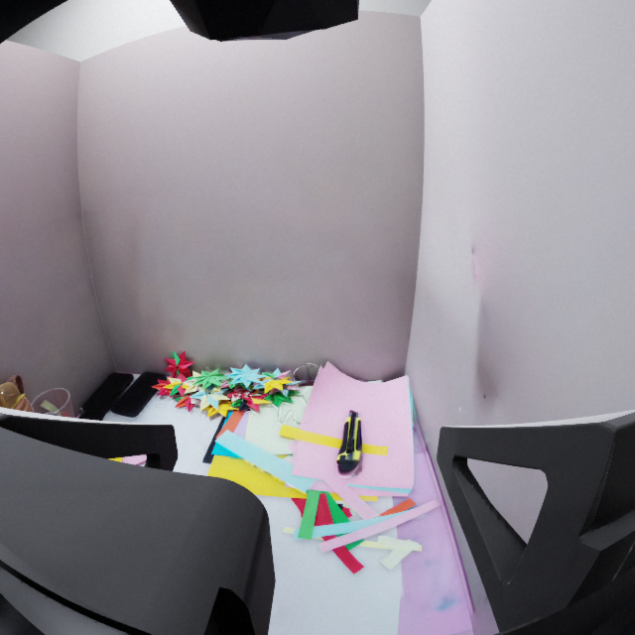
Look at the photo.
**distance from camera to the light blue offcut?
a: 0.797 m b: 0.411 m**
b

**Is 0.6 m more than the distance from the fingertips to the spot at <533, 58>?
a: Yes b: No**
a

**Ignoring left-right and up-down, how far ahead of the fingers along the gripper's axis is the spot at <614, 209>?
a: 0.046 m b: 0.075 m c: 0.029 m d: 0.120 m**
a

**Work out how much the end effector should move sideways and vertically to point at the light blue offcut.
a: left 0.032 m / up 0.289 m b: right 0.032 m / down 0.289 m c: left 0.032 m / down 0.289 m d: right 0.032 m / up 0.289 m**
b

**Which side of the fingers is the spot at <378, 577> on, and how far over?
a: right 0.089 m b: left 0.089 m**
a

**Need to align with the spot at <614, 209>: what's my horizontal and vertical correction?
a: left 0.213 m / down 0.120 m b: right 0.213 m / down 0.120 m c: left 0.213 m / up 0.120 m d: right 0.213 m / up 0.120 m**
d

**Is the gripper going to be short of the spot at <378, 577> even after moving 0.09 m in the direction it points?
a: Yes b: No**
a

